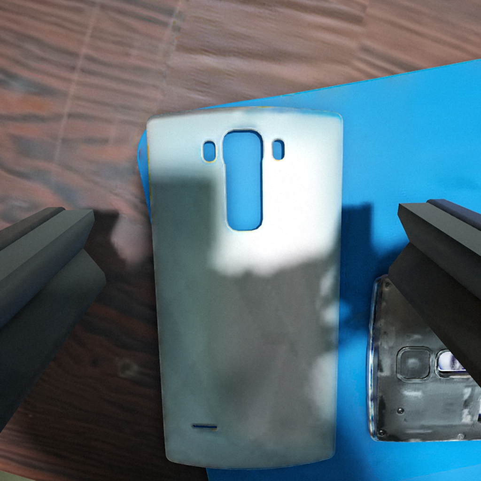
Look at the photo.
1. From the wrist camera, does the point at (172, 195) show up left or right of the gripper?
left
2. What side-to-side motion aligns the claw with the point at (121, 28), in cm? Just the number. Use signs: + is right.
-4.3
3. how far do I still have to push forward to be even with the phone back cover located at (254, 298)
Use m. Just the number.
0.010
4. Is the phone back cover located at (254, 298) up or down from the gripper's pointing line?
down
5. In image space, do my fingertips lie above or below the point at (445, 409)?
above
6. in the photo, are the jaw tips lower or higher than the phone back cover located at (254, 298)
higher
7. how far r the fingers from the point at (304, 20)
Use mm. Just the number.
77
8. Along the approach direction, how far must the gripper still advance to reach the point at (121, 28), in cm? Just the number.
4.1
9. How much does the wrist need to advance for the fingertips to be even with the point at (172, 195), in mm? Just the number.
21
